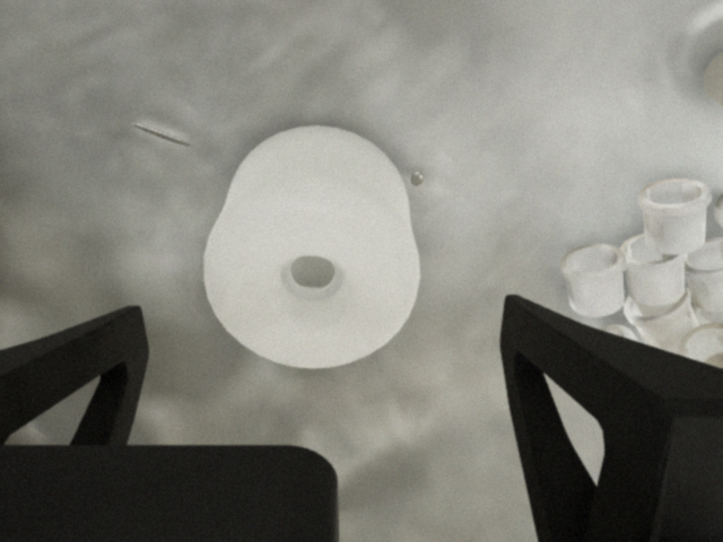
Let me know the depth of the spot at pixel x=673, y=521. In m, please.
about 0.088 m
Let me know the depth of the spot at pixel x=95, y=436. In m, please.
about 0.140 m
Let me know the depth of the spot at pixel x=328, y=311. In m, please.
about 0.182 m
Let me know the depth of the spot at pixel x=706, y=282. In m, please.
about 0.211 m
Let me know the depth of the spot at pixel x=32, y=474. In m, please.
about 0.077 m
